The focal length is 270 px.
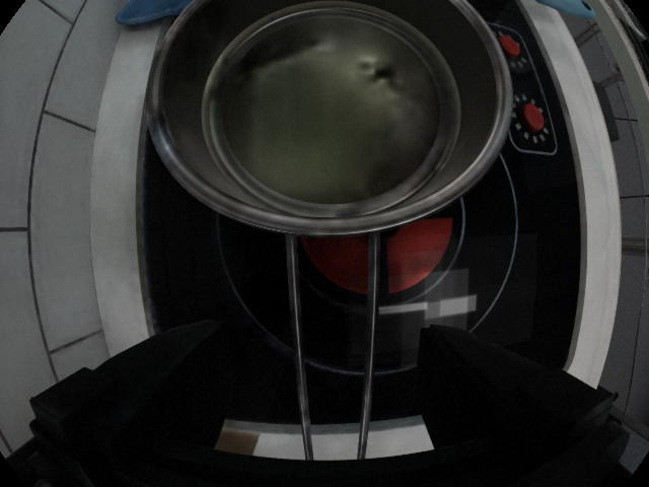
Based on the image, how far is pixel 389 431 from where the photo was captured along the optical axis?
90 mm

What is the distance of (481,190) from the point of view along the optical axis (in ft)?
0.264

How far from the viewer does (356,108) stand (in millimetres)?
79

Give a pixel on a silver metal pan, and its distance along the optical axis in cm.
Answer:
(317, 117), 8.0 cm

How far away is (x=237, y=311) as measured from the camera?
0.085m

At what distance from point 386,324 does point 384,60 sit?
0.304ft

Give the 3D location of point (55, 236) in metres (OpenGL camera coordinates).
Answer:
(-0.112, 0.003, -0.070)

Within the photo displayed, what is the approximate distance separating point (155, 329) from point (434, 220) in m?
0.111

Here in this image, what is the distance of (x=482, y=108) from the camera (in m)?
0.060

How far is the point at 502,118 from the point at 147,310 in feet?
0.439

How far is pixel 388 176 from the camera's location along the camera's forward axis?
0.080m

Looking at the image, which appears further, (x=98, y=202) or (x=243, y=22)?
(x=98, y=202)

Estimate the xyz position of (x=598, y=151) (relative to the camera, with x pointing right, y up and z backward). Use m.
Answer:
(0.145, 0.049, -0.080)

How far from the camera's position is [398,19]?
0.073m

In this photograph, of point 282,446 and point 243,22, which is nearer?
point 243,22

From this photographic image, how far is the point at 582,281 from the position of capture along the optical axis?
0.079 metres

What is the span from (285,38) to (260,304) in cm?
9.8
